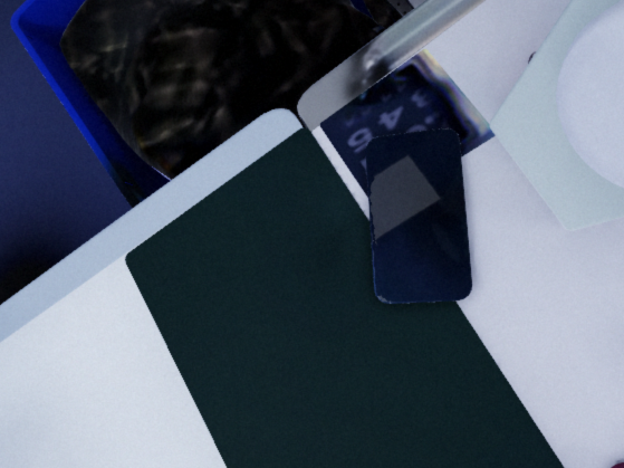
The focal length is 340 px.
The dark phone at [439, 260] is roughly 0.08 m across.
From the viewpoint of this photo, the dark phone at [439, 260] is 0.29 m away.
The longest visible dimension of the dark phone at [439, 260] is 0.15 m.
